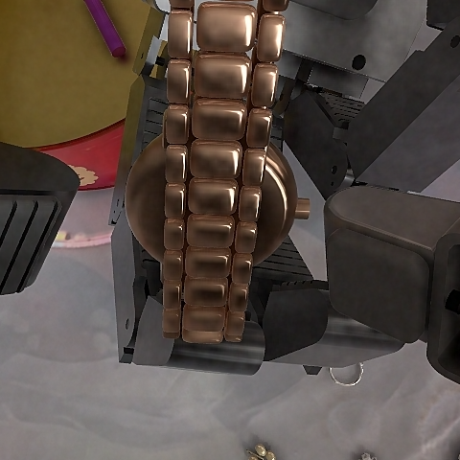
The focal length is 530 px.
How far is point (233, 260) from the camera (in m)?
0.10
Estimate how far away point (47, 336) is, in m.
0.38
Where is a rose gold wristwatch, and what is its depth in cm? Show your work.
Pixel: (243, 199)
Edges: (130, 172), (293, 172)
Span in pixels = 293 - 130 = 163 px
True span ≈ 2.8 cm
Depth = focal length × true span / span in pixels = 530 × 2.8 / 163 = 9.1 cm
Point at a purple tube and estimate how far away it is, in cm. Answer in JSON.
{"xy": [94, 10], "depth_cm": 39.9}
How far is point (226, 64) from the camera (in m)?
0.08
